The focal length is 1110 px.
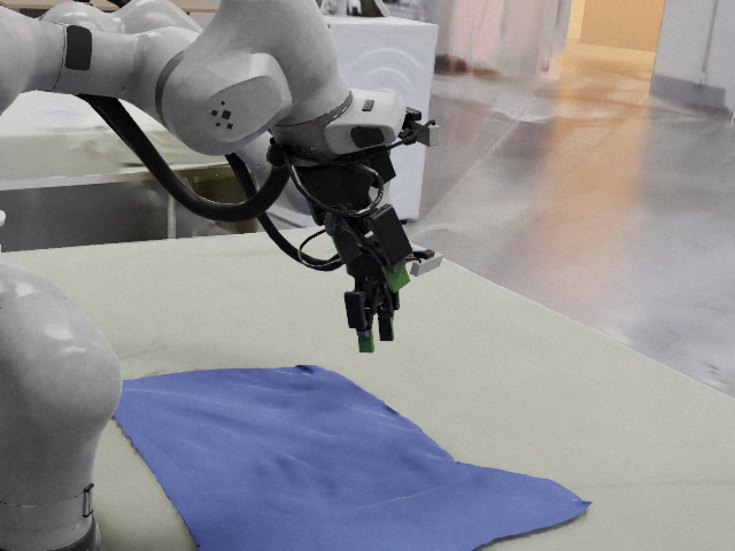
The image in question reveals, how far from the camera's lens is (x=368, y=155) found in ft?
3.589

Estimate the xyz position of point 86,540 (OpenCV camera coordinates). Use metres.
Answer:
(-0.281, 0.265, 1.110)

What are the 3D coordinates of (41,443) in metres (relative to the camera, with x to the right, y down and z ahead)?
(-0.291, 0.150, 0.989)

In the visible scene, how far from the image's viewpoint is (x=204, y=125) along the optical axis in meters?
0.993

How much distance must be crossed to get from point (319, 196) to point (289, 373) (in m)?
0.870

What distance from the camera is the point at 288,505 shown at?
150.3 centimetres

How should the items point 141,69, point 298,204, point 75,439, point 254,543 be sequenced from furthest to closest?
point 298,204 > point 254,543 > point 141,69 > point 75,439

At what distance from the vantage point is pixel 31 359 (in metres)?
0.956

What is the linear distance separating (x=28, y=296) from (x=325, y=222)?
321 millimetres

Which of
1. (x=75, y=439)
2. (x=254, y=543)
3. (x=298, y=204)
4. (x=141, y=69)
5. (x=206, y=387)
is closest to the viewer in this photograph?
(x=75, y=439)

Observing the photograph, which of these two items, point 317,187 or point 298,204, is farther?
point 298,204

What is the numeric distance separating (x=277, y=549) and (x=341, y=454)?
0.954ft

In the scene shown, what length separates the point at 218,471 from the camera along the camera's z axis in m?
1.580

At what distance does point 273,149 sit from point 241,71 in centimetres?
10.5

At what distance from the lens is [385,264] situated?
1.135m

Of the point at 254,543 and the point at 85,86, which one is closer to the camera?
the point at 85,86

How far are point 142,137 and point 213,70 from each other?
7.30 inches

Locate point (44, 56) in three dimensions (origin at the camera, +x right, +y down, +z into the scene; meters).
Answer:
(-0.294, -0.199, 1.007)

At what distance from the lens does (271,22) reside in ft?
3.266

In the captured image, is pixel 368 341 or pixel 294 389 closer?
pixel 368 341

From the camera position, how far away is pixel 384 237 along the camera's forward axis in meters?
1.102

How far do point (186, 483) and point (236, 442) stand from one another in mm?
148

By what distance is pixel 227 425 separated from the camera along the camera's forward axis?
1.732 m
